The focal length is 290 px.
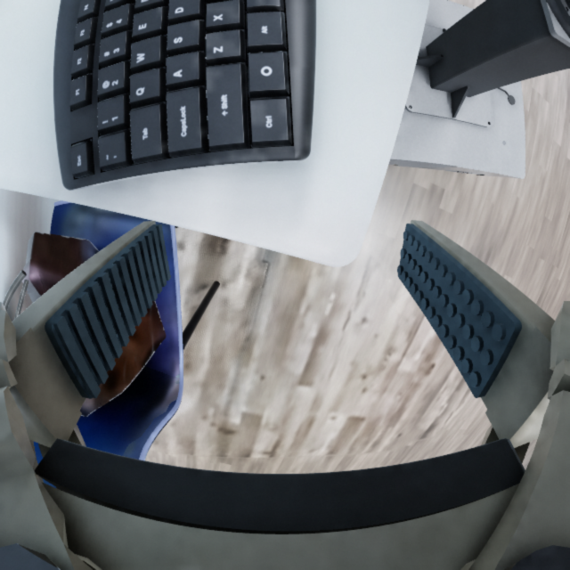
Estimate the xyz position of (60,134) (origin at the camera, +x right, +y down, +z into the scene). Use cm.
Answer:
(-12.1, -8.1, 10.8)

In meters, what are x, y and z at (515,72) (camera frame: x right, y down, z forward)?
(0.415, -0.383, 0.302)

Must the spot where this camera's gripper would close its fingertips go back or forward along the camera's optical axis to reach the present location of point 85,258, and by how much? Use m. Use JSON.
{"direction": "forward", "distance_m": 0.373}

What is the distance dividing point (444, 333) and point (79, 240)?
0.609 m

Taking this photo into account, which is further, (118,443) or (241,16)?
(118,443)

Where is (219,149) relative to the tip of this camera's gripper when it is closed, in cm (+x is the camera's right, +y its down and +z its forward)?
(-2.9, -4.3, 1.8)

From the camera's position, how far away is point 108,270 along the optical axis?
0.184 feet

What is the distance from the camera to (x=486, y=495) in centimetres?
1.5

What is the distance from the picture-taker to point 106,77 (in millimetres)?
98

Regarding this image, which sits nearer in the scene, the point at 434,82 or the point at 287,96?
the point at 287,96

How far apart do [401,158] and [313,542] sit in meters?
0.697

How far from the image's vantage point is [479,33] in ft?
0.931

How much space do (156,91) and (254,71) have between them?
0.046 meters

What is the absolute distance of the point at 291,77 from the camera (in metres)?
0.107

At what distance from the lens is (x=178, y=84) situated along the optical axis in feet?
0.341

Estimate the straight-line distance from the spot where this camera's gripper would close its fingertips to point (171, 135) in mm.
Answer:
72

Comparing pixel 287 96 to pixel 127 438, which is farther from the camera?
pixel 127 438

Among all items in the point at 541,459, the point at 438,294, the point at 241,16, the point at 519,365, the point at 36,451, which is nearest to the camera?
the point at 541,459

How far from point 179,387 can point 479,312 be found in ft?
2.265

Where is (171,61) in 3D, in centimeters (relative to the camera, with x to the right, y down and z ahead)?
(-5.2, -10.3, 9.9)

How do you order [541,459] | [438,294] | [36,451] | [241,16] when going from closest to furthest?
[541,459] → [438,294] → [241,16] → [36,451]

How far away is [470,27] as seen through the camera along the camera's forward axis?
0.975 feet

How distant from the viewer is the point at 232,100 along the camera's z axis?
0.108 metres

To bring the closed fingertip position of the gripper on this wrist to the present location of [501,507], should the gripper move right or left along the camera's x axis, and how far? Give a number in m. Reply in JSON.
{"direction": "right", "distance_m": 0.018}

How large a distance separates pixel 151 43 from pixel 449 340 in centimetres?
16.6

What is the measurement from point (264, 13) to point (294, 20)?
14 mm

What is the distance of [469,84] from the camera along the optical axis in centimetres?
42.5
